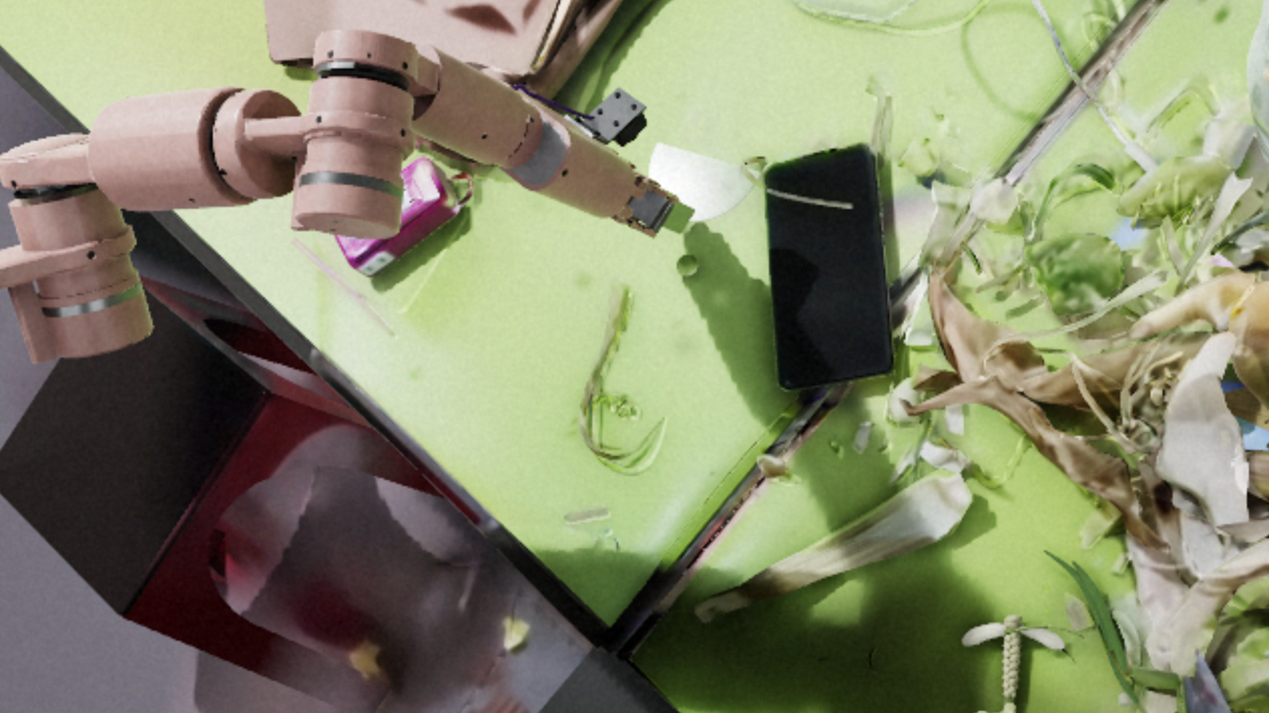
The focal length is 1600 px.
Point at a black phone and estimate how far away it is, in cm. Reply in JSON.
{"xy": [820, 344], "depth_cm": 107.5}
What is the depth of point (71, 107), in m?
1.512
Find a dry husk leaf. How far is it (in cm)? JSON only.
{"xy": [1199, 432], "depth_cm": 93.1}
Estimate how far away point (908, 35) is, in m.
1.116
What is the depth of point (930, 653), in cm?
100.9
